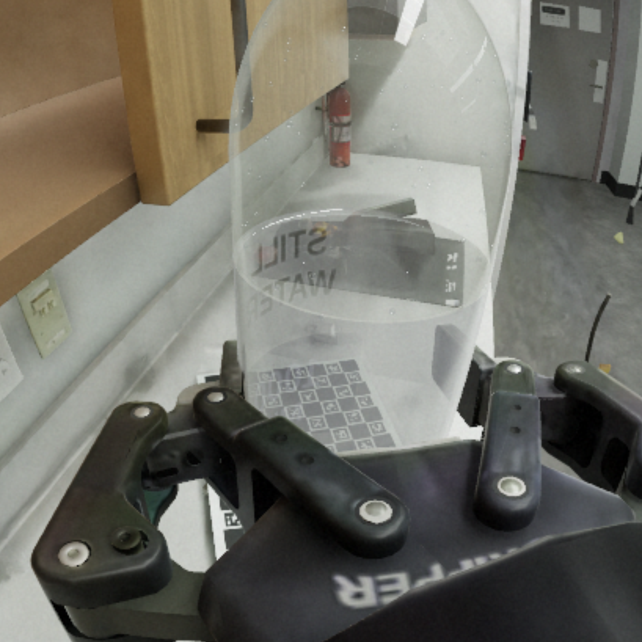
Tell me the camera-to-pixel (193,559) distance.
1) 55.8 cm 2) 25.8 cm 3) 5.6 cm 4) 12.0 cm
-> 1
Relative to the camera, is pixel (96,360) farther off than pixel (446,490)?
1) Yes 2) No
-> 1
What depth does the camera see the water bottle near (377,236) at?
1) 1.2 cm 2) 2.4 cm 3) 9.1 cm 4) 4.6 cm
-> 3
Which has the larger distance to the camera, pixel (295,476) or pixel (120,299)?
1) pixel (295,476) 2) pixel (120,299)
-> 2
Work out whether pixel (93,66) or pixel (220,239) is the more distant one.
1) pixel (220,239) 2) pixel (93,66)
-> 1
